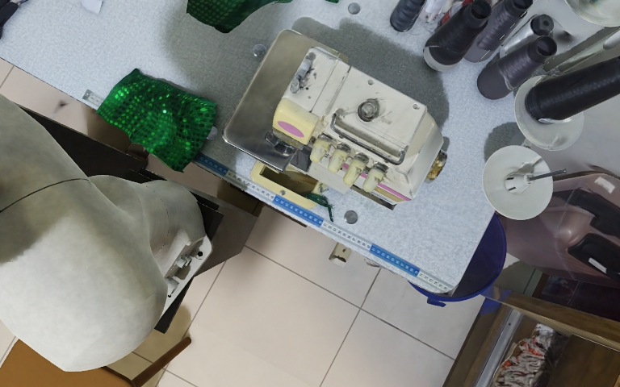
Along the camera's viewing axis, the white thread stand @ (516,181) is 68.2 cm out.
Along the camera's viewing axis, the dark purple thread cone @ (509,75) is 73.2 cm out.
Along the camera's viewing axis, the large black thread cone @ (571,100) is 63.8 cm out.
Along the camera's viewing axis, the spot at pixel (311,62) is 58.0 cm out.
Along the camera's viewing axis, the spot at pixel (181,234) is 58.2 cm out.
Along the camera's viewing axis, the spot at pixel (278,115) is 59.8 cm out.
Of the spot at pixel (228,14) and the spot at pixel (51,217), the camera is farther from the spot at pixel (228,14).
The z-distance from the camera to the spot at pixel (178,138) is 76.8 cm.
